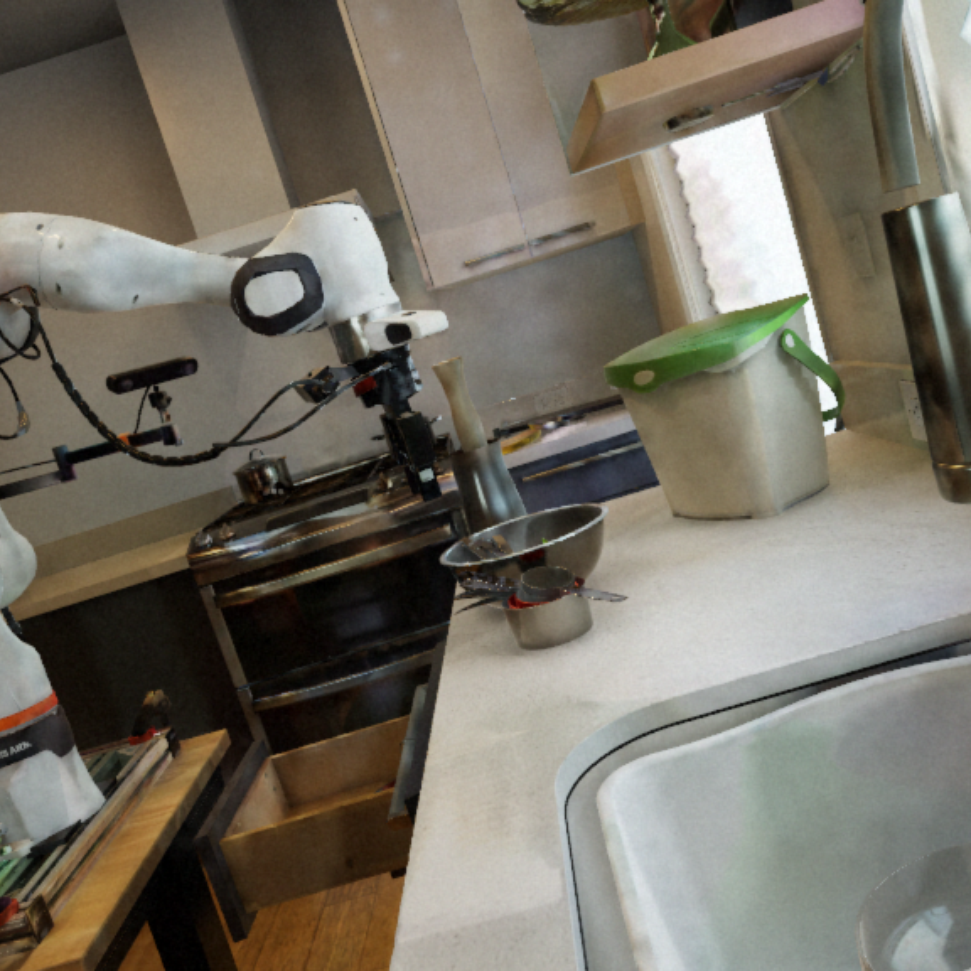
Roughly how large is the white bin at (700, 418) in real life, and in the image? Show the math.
Physical size: about 25.6 cm
Edge pixels: (700, 320), (773, 515)
Size in pixels = sqrt((773 - 700)^2 + (515 - 320)^2) = 208 px
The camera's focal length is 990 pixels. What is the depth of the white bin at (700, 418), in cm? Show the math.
Depth = focal length * physical size / size in pixels = 990 * 25.6 / 208 = 121.8 cm
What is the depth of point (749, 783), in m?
0.722
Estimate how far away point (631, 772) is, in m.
0.714
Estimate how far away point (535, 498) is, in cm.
268.0
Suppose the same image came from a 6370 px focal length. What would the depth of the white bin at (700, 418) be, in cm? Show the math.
Depth = focal length * physical size / size in pixels = 6370 * 25.6 / 208 = 784.0 cm
